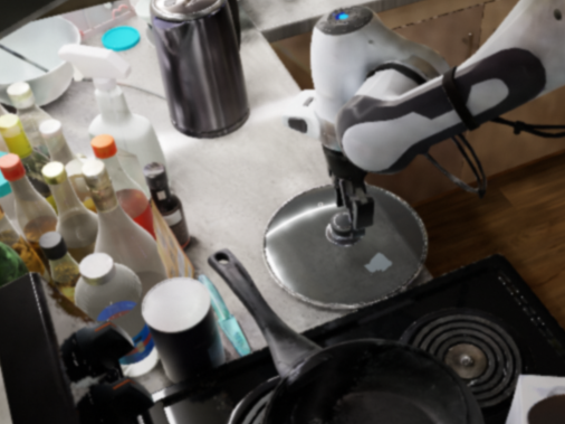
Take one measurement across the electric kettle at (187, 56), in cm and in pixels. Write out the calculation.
Real size ≈ 13.9 cm
Opposite edges: (158, 60), (239, 51)
Size in the image = √((239 − 158)² + (60 − 51)²) = 81 px
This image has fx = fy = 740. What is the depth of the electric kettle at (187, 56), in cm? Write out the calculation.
Distance = focal length × real size / size in the image = 740 × 13.9 / 81 = 127.0 cm
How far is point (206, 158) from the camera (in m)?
1.328
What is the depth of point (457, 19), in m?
1.846
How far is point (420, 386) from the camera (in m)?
0.941
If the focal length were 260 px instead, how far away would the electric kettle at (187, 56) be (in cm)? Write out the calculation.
Distance = focal length × real size / size in the image = 260 × 13.9 / 81 = 44.6 cm
